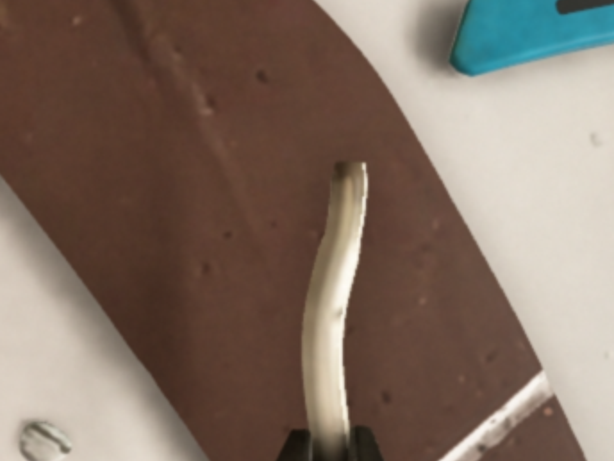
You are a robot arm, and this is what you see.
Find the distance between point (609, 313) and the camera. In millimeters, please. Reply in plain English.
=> Relative to the camera, point (609, 313) sits at a depth of 123 millimeters.
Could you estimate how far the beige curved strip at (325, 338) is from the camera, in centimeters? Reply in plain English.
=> The beige curved strip at (325, 338) is at a depth of 8.4 centimeters.
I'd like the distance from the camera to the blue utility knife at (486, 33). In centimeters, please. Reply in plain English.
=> The blue utility knife at (486, 33) sits 11.4 centimeters from the camera.
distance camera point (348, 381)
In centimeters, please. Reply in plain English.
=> The distance from the camera to point (348, 381) is 11.7 centimeters.
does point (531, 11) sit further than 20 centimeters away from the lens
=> no
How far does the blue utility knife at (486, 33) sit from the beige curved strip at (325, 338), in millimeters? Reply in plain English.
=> Measured point to point, the beige curved strip at (325, 338) and the blue utility knife at (486, 33) are 102 millimeters apart.
